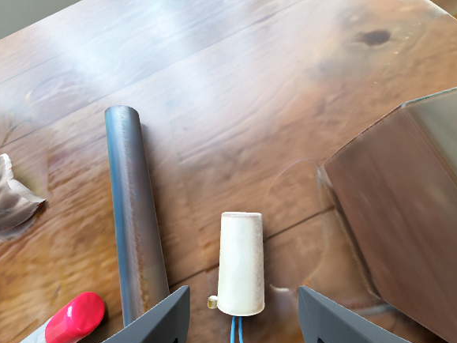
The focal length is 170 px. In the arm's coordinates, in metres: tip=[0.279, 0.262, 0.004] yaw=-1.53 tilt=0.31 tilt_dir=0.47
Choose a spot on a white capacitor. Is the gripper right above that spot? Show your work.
White capacitor: at (241, 298)
Spot straight below the gripper: (247, 276)
Gap right in the picture: about -0.003 m
Gap up in the picture: about -0.010 m
Picture right, in the arm's axes = (cos(yaw), sin(yaw)) = (cos(-1.53), sin(-1.53)) = (0.041, -0.999)
Picture up, in the arm's axes = (-sin(yaw), cos(yaw)) = (0.999, 0.041)
Move = gap right * picture right + gap up * picture up = -0.003 * (0.041, -0.999) + (-0.010) * (0.999, 0.041) = (-0.010, 0.003) m
Target = tip + move = (0.279, 0.262) + (-0.010, 0.003) = (0.269, 0.265) m
Distance to move = sqrt((-0.010)^2 + 0.003^2) = 0.010 m
Lined up (within 0.02 m)? 0.010 < 0.02, so yes
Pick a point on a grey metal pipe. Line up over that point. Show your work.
Grey metal pipe: at (138, 212)
Spot straight below the gripper: (247, 276)
Gap right in the picture: about -0.074 m
Gap up in the picture: about 0.034 m
Picture right, in the arm's axes = (cos(yaw), sin(yaw)) = (cos(-1.53), sin(-1.53)) = (0.041, -0.999)
Picture up, in the arm's axes = (-sin(yaw), cos(yaw)) = (0.999, 0.041)
Move = gap right * picture right + gap up * picture up = -0.074 * (0.041, -0.999) + 0.034 * (0.999, 0.041) = (0.031, 0.075) m
Target = tip + move = (0.279, 0.262) + (0.031, 0.075) = (0.310, 0.337) m
Distance to move = sqrt(0.031^2 + 0.075^2) = 0.081 m
Already lined up (within 0.02 m)? 0.081 >= 0.02, so no
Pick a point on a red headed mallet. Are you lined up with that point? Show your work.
Red headed mallet: at (71, 325)
Spot straight below the gripper: (247, 276)
Gap right in the picture: about -0.106 m
Gap up in the picture: about -0.031 m
Picture right, in the arm's axes = (cos(yaw), sin(yaw)) = (cos(-1.53), sin(-1.53)) = (0.041, -0.999)
Picture up, in the arm's axes = (-sin(yaw), cos(yaw)) = (0.999, 0.041)
Move = gap right * picture right + gap up * picture up = -0.106 * (0.041, -0.999) + (-0.031) * (0.999, 0.041) = (-0.035, 0.105) m
Target = tip + move = (0.279, 0.262) + (-0.035, 0.105) = (0.244, 0.367) m
Distance to move = sqrt((-0.035)^2 + 0.105^2) = 0.111 m
Lined up (within 0.02 m)? 0.111 >= 0.02, so no
